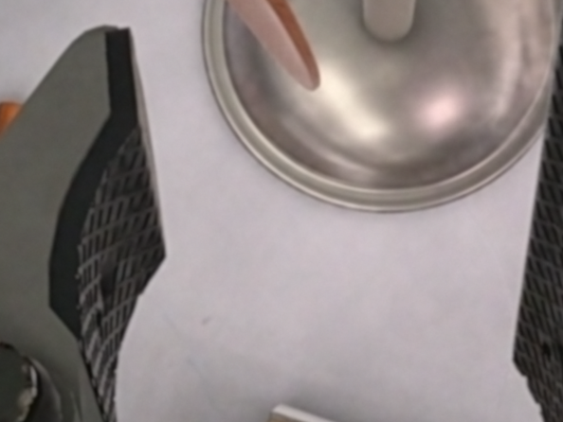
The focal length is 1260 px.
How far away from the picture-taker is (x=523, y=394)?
0.486 m

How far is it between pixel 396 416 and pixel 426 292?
49 millimetres

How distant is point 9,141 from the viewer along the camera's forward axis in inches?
4.41

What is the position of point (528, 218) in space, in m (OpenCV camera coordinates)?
(0.098, 0.003, 0.493)

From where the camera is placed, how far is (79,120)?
0.370 ft

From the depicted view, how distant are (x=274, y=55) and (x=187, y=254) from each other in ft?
0.642

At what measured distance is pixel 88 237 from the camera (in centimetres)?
10.8

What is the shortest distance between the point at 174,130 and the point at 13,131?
39.4 cm

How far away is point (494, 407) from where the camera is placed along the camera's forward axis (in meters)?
0.487

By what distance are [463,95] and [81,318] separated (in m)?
0.400

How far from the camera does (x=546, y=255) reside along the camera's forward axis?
122 mm

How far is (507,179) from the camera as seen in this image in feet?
1.624

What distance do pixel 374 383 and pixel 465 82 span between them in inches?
4.83

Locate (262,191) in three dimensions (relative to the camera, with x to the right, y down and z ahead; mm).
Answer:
(-8, -8, 501)

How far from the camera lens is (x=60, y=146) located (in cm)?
11.1

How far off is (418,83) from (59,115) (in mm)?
383

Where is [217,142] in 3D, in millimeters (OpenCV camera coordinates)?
(-26, -28, 504)

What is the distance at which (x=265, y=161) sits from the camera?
50.0cm
